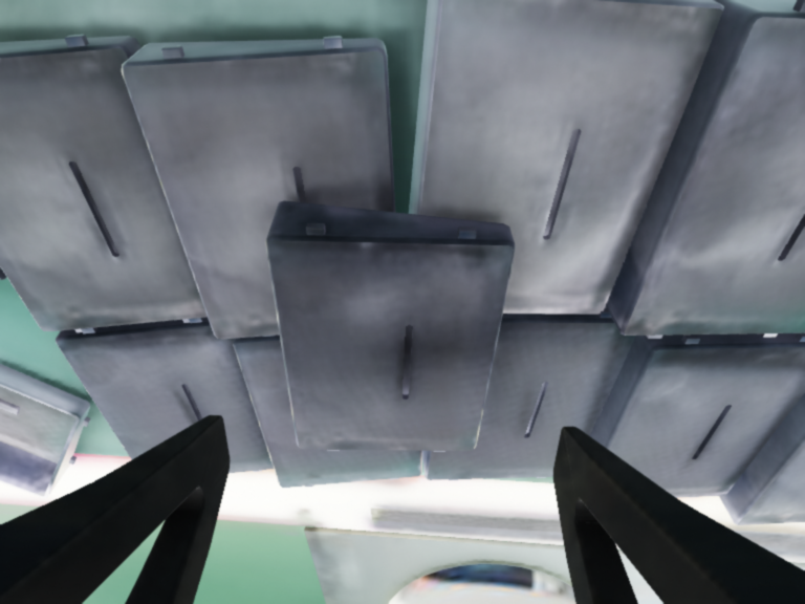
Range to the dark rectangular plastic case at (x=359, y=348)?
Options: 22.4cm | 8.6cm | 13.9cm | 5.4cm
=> 13.9cm
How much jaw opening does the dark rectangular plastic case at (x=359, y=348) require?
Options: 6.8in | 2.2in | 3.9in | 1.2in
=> 2.2in
